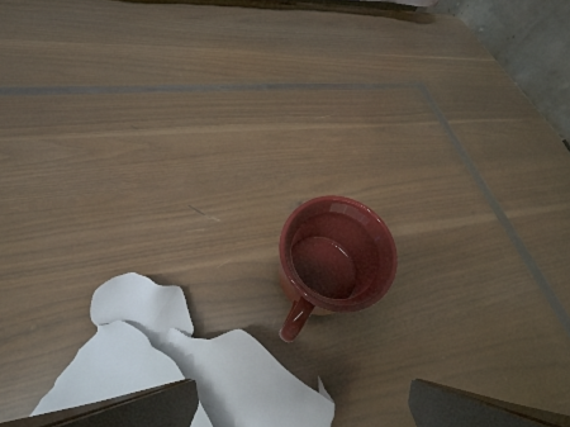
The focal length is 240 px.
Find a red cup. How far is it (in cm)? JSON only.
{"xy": [337, 264], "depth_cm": 25.8}
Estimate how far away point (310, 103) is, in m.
0.367
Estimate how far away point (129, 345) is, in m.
0.177
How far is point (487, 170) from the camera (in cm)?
36.5
